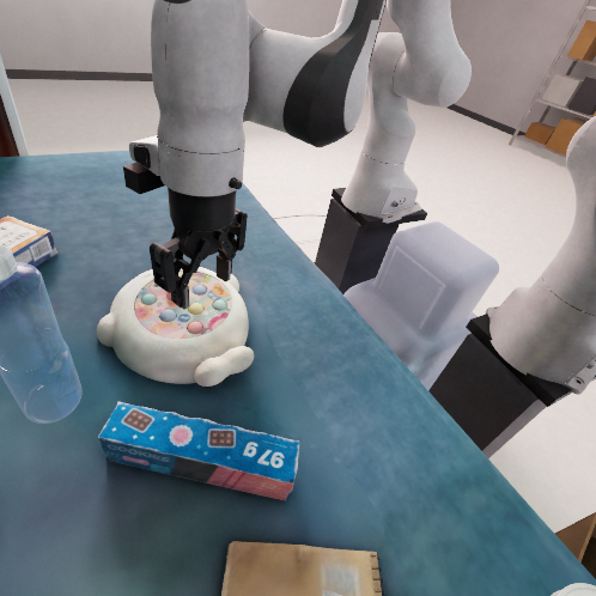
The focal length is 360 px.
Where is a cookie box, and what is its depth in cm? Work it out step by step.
Pixel: (123, 438)
Opposite edges: (103, 427), (296, 471)
Apparent size = √((296 − 103)² + (471 − 427)²) = 198 px
Actual size ≈ 21.1 cm
Depth = focal length × actual size / apparent size = 360 × 21.1 / 198 = 38.4 cm
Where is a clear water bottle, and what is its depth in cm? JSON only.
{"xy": [28, 322], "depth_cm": 33.2}
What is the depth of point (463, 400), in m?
0.695
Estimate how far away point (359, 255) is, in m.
0.978
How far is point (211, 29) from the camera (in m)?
0.285
